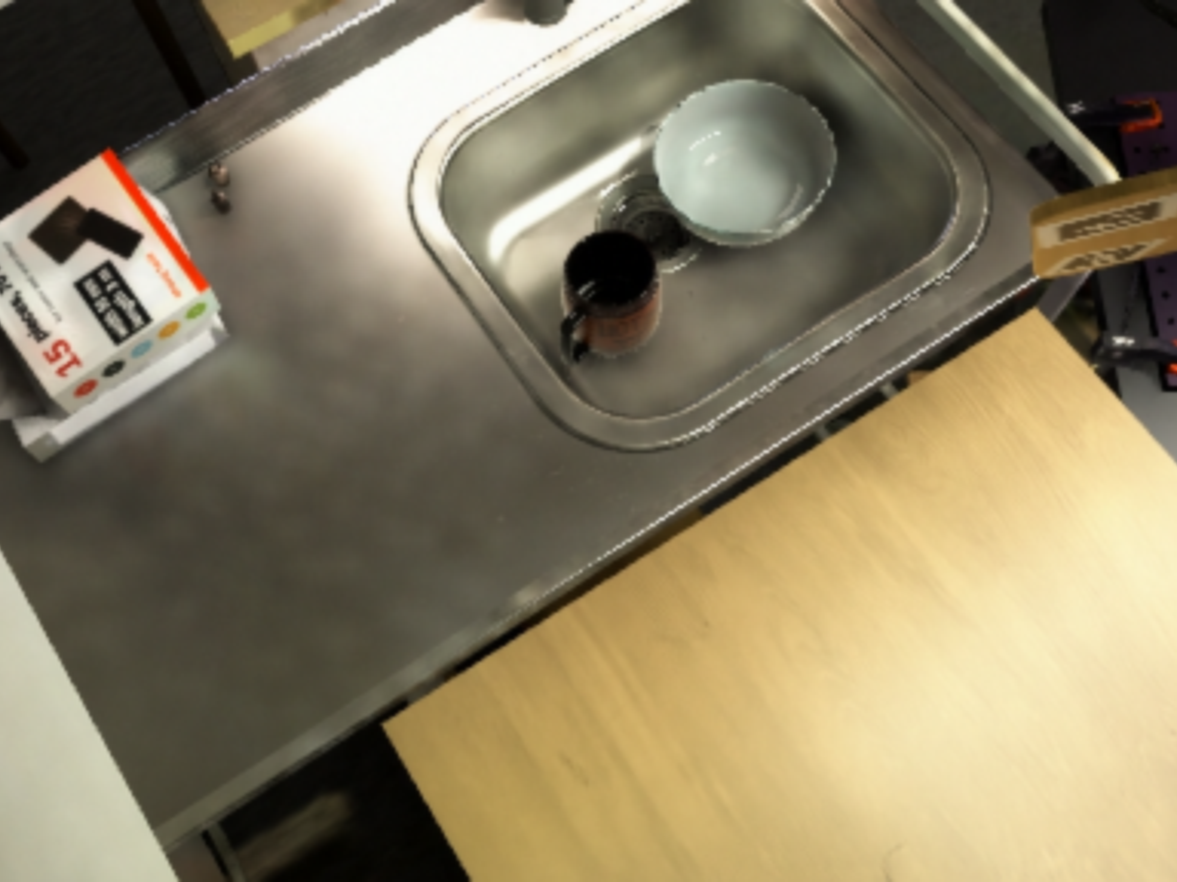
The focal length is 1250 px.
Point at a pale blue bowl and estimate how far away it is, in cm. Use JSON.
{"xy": [712, 185], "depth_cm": 129.1}
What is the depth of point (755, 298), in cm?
125.4
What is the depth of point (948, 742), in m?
0.948
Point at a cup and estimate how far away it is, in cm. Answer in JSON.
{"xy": [626, 292], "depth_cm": 126.4}
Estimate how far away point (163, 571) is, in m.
1.059
